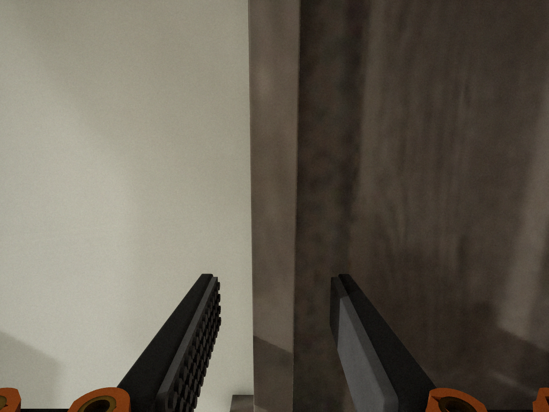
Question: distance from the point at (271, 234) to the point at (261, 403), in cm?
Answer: roughly 5.8 cm

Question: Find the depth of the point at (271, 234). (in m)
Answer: Somewhere near 0.094 m.

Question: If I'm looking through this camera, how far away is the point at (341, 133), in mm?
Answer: Close to 152 mm.

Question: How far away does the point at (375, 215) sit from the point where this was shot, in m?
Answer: Maybe 0.162 m.

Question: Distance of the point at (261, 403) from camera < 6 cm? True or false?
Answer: False.

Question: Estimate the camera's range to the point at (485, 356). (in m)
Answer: 0.181 m.

